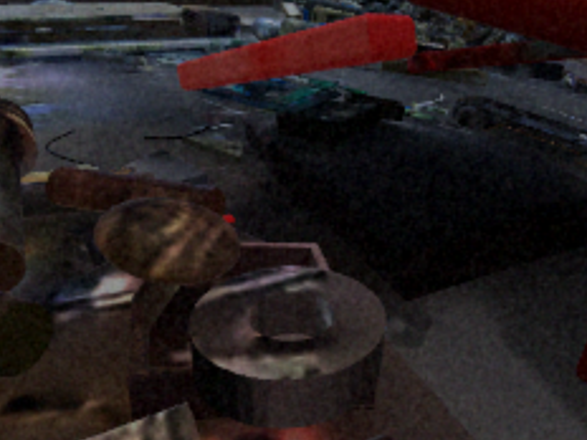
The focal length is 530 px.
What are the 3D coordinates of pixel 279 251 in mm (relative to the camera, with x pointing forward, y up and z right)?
(228, -13, -2)

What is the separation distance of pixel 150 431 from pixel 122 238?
7.3 cm

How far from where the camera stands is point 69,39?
0.791m

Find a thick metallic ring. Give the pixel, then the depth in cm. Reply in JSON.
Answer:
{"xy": [315, 390], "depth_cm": 13.4}

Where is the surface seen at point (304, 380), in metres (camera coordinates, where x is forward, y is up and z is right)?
(0.132, -0.039, 0.005)

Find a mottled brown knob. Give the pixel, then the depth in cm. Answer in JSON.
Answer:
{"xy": [203, 251], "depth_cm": 19.3}

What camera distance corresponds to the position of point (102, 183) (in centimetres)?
25.2

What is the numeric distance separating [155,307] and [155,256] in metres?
0.028

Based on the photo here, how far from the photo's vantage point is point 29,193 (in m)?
0.299

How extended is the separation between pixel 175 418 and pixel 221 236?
79mm

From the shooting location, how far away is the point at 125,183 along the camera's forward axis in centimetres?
24.8

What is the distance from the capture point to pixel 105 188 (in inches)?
9.87

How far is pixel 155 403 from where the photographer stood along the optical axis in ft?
0.540

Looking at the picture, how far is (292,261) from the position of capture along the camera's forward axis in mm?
230

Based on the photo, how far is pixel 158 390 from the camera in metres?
0.163

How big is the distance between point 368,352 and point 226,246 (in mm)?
78
